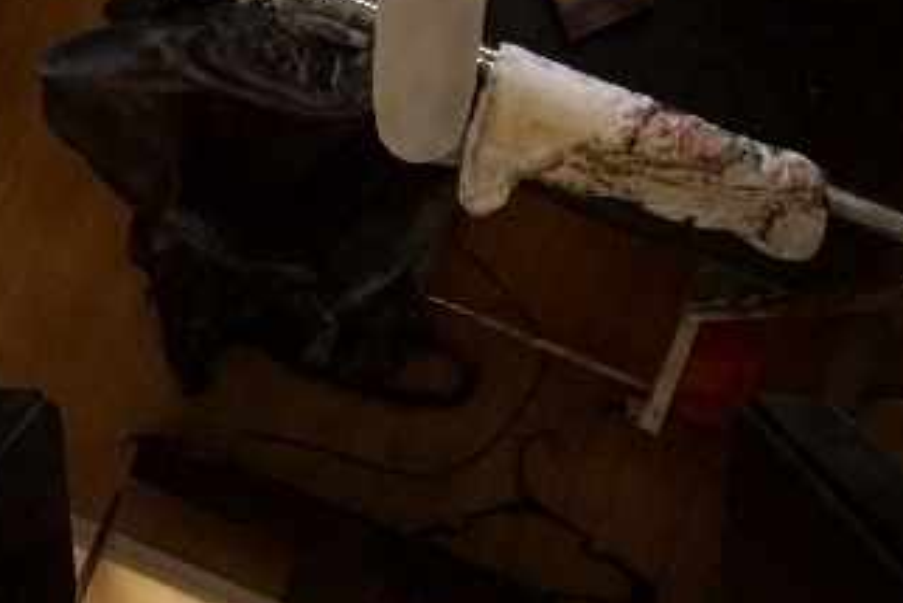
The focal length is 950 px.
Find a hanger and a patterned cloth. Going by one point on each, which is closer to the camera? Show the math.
Hanger: pixel (649, 595), depth: about 144.0 cm
Patterned cloth: pixel (671, 175), depth: about 71.2 cm
Comparison: 71.2 < 144.0
Closer to the camera: patterned cloth
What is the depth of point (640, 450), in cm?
146.7
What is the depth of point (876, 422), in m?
1.078
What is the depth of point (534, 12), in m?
1.083
